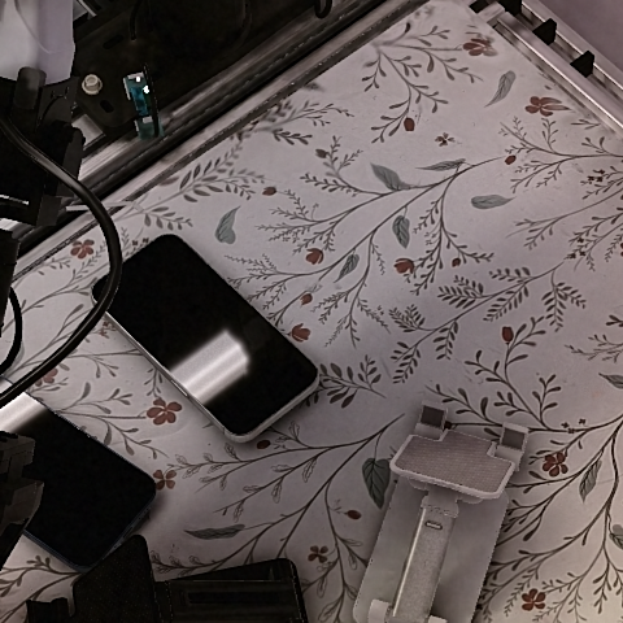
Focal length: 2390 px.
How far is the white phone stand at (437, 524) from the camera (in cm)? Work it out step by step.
True span ≈ 6.7 cm
Edge pixels: (386, 510), (496, 540)
Apparent span = √((496 − 386)² + (540 − 510)²) = 114 px
Distance from the camera = focal length × true span / apparent span = 2390 × 6.7 / 114 = 140.5 cm
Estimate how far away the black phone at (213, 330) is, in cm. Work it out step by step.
True span ≈ 7.2 cm
Edge pixels: (167, 379), (245, 298)
Apparent span = √((245 − 167)² + (379 − 298)²) = 112 px
Distance from the camera = focal length × true span / apparent span = 2390 × 7.2 / 112 = 153.6 cm
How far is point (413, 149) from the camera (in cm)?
155.0
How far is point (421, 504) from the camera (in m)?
1.406
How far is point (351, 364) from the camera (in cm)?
146.4
